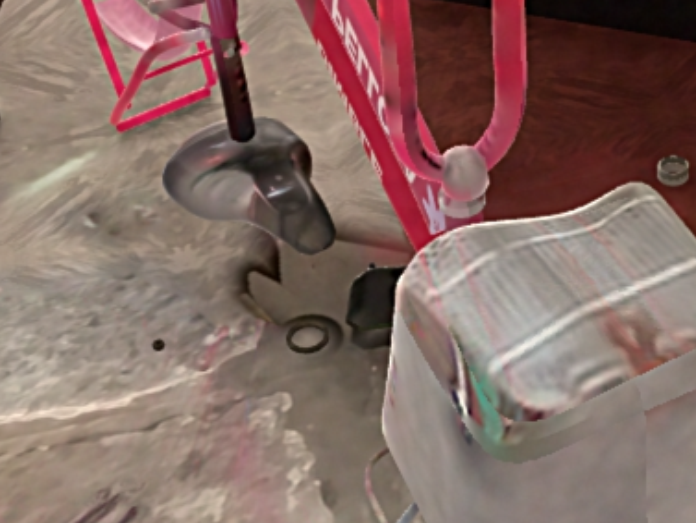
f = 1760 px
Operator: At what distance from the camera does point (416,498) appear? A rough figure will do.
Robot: About 4 ft
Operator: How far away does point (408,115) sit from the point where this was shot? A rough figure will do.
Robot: About 4 ft
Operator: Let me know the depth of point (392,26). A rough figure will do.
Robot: About 4 ft
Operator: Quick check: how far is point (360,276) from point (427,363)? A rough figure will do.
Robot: About 2 ft
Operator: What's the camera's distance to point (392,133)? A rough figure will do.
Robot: About 4 ft
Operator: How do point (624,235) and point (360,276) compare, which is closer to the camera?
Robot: Point (624,235)
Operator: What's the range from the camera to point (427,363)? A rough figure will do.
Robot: About 4 ft
